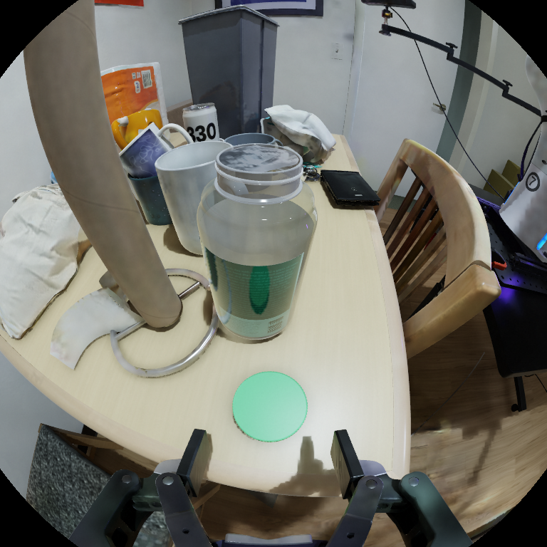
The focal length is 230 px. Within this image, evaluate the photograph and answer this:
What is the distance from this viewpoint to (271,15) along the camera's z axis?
73.7 centimetres

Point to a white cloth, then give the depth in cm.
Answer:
(298,137), 40.8 cm

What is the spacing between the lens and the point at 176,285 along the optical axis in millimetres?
256

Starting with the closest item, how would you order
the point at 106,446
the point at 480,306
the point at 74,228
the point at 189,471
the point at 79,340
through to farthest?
the point at 189,471 → the point at 480,306 → the point at 79,340 → the point at 74,228 → the point at 106,446

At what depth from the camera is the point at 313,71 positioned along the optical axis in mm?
1010

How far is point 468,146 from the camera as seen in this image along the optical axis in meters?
1.065

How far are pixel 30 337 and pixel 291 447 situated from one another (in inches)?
14.37

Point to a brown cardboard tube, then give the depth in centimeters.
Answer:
(77,169), 8.5 centimeters

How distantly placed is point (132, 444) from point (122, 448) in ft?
3.042

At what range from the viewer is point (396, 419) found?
0.159 m

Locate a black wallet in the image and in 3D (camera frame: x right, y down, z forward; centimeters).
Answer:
[348,193], at (12.3, -13.2, 35.1)

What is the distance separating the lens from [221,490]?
586mm

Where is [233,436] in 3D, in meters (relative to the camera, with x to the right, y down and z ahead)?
(-0.033, 0.133, 0.155)

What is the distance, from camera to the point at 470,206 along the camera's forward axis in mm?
212

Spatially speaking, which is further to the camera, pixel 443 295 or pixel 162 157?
pixel 162 157

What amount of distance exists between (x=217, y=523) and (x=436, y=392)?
1.105 meters

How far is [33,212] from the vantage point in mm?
195

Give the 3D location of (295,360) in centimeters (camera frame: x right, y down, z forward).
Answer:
(2.1, 8.0, 20.1)

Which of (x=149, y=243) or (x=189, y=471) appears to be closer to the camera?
(x=189, y=471)

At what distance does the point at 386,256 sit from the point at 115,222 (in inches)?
12.17

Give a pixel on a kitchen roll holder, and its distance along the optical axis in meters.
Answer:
(193, 357), 0.193 meters

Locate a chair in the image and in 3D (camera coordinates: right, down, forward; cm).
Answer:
(459, 307), at (17.0, 3.1, 16.3)

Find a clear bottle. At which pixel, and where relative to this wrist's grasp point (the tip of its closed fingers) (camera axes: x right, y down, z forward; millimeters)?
(262,247), offset (-4, -112, 2)
